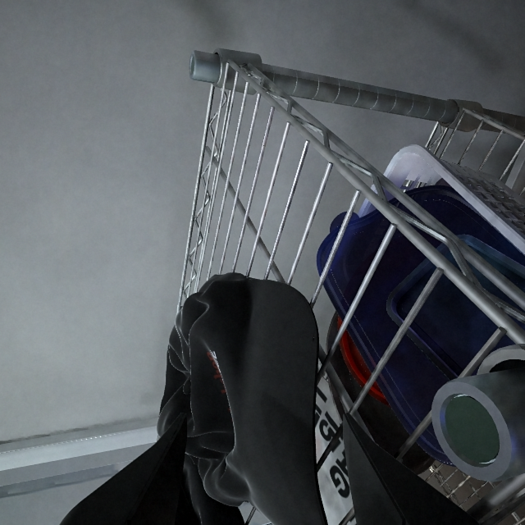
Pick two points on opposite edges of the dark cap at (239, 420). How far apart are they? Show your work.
True size ≈ 17.3 cm
Opposite edges: (232, 272), (243, 501)
Apparent size = √((243 − 232)² + (501 − 272)²) = 229 px
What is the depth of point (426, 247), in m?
0.154
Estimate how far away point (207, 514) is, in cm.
32.6
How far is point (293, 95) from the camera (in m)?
0.416
